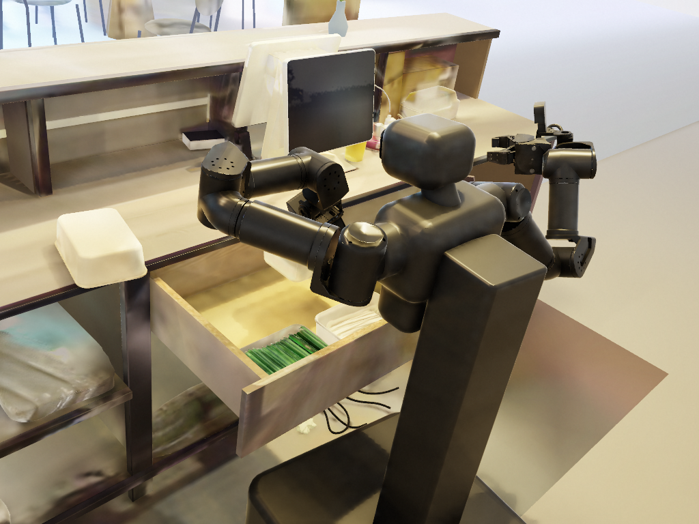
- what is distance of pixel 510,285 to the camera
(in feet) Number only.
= 4.0
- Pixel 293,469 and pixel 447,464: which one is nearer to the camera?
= pixel 447,464
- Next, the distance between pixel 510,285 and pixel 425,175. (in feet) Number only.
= 0.8
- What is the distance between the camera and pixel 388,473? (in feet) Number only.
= 5.2
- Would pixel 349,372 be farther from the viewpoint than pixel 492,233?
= yes
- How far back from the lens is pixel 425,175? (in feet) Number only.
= 4.2
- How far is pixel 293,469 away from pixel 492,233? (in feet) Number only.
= 2.8
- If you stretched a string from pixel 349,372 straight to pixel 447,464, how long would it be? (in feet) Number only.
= 1.0
